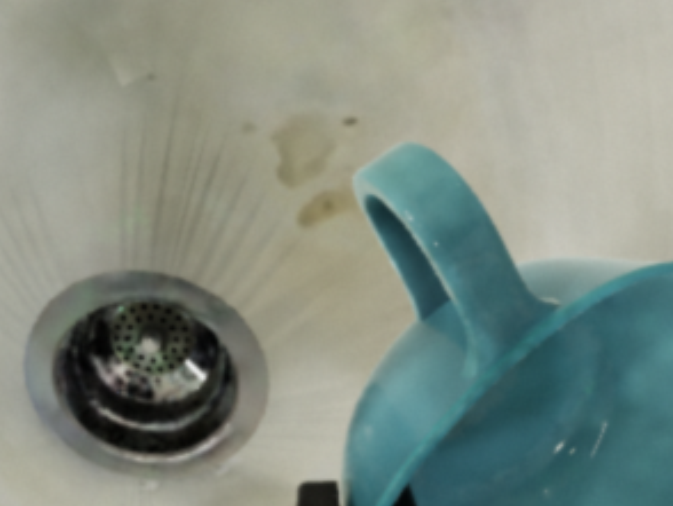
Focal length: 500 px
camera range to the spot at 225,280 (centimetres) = 21
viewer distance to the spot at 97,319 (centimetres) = 24
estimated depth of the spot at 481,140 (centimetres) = 21
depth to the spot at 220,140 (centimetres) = 19
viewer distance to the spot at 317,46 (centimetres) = 18
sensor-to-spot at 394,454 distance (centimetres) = 7
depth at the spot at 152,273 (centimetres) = 19
